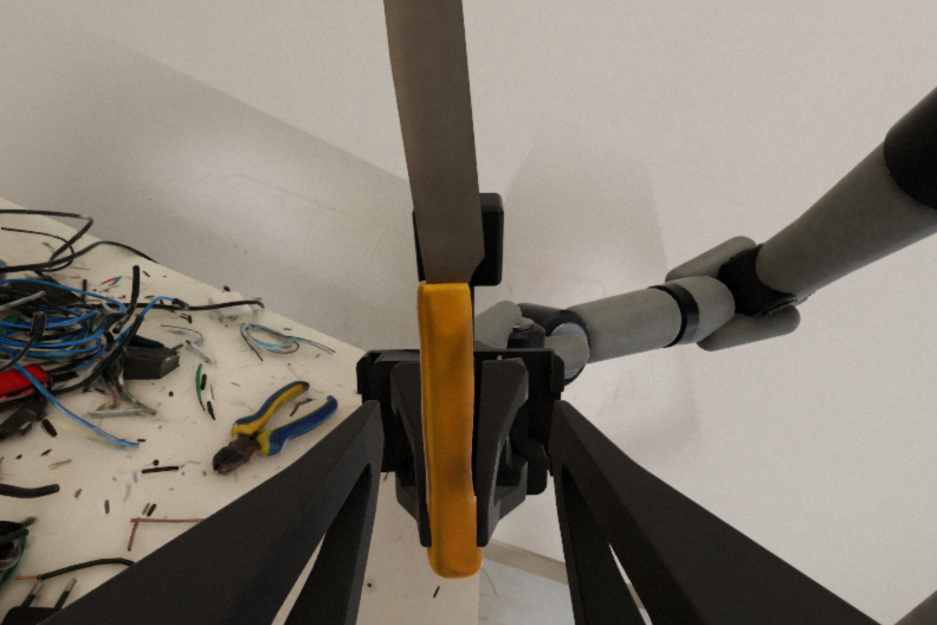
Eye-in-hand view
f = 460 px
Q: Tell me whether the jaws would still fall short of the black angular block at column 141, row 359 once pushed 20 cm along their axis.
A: Yes.
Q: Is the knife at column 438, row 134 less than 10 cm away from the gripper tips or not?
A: Yes.
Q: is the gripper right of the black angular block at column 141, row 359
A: Yes.
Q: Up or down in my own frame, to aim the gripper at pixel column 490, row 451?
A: Move the gripper down.
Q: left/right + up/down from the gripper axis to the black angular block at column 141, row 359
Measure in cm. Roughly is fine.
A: You'd move 29 cm left and 16 cm down.
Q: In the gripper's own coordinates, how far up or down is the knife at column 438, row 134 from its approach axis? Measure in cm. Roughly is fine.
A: It's 6 cm up in the gripper's frame.
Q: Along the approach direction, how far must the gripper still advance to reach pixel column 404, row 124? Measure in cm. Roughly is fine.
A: 2 cm from the fingertips.
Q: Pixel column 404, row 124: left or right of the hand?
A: I'm going with left.
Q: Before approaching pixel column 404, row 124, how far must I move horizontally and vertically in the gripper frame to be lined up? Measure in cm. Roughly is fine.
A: Move 1 cm left and 6 cm up.
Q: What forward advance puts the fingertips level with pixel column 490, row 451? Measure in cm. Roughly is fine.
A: Pixel column 490, row 451 is 3 cm ahead.
